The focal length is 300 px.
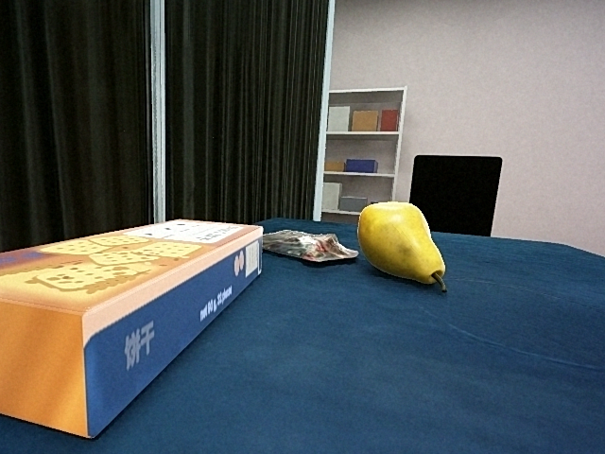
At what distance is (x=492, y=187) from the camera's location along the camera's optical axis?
1.552 metres

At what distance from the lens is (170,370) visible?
13.8cm

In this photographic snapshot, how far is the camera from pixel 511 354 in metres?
0.182

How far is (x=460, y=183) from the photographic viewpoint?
158.3 centimetres

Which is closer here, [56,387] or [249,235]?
[56,387]

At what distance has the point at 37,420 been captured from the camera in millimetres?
99

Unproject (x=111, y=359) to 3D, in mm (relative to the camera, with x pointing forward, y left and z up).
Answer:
(101, 68, -47)

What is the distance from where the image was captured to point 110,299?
100 mm

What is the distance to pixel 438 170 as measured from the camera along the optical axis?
160.0 centimetres

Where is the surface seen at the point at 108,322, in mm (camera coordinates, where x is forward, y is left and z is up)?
(99, 67, -33)

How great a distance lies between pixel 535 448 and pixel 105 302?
0.162 m

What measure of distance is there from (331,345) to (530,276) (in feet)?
0.997

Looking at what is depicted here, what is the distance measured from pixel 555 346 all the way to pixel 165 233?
26.8cm

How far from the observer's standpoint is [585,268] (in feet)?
1.388

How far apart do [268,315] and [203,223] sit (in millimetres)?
121

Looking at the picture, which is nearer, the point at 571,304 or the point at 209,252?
the point at 209,252

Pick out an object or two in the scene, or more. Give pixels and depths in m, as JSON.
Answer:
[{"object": "yellow fruit", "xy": [411, 246], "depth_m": 0.287}, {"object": "snack bag", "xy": [311, 245], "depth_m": 0.357}]

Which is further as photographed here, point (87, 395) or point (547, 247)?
point (547, 247)
